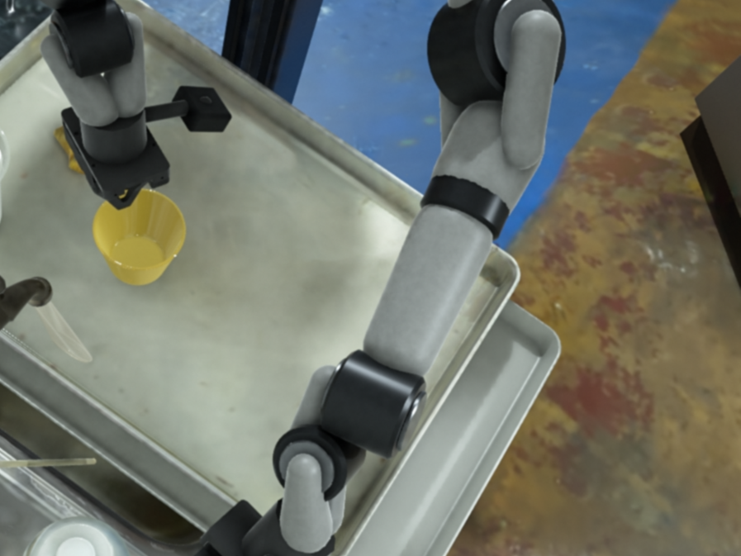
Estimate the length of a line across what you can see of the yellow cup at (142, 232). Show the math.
Actual size ≈ 8.9 cm
Edge pixels: (103, 256), (180, 211)
Size in pixels = √((180 − 103)² + (256 − 211)²) = 89 px
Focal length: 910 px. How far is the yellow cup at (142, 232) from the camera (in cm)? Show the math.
Depth = focal length × actual size ÷ size in pixels = 910 × 8.9 ÷ 89 = 91.0 cm
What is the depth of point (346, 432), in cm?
63.6
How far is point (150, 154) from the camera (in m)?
0.82
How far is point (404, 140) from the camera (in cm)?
206.4
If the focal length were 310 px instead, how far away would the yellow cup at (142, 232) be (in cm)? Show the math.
Depth = focal length × actual size ÷ size in pixels = 310 × 8.9 ÷ 89 = 31.0 cm
